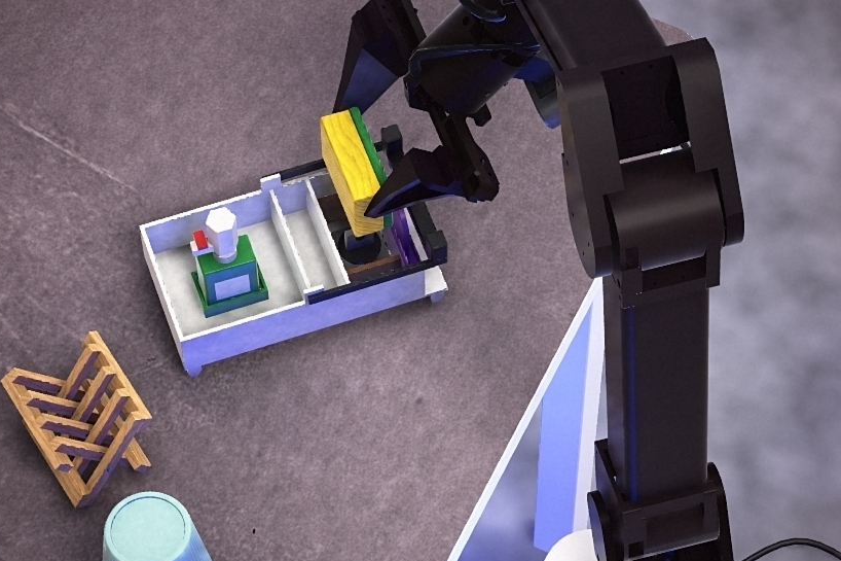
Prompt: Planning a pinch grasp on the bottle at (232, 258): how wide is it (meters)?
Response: 0.04

